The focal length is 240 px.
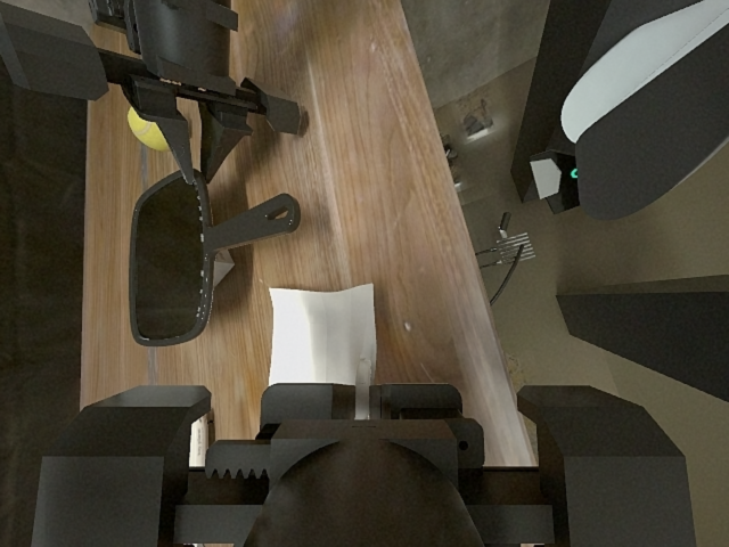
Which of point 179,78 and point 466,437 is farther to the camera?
point 179,78

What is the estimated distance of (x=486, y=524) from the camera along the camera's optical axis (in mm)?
69

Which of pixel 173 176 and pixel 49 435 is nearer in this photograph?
pixel 173 176

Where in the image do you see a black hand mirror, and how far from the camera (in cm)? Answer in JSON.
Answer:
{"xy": [175, 258], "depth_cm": 25.4}

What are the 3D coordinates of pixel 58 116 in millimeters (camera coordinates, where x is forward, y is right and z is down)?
(561, -713, -365)

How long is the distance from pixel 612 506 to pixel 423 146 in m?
0.225

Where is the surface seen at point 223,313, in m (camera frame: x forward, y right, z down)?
(0.303, -0.177, 0.051)

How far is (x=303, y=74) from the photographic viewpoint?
0.279 metres

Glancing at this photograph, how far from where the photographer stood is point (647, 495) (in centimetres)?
6.5

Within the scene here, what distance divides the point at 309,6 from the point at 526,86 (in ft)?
3.496

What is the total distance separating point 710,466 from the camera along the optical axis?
0.674 metres

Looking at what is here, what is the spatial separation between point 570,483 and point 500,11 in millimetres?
1212

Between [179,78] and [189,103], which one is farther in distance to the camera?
[189,103]

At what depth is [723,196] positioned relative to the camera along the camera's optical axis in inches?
27.82

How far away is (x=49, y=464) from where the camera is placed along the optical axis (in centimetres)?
6.5

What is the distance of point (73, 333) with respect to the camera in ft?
1.579

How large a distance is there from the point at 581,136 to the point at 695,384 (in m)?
0.388

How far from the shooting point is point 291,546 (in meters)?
0.038
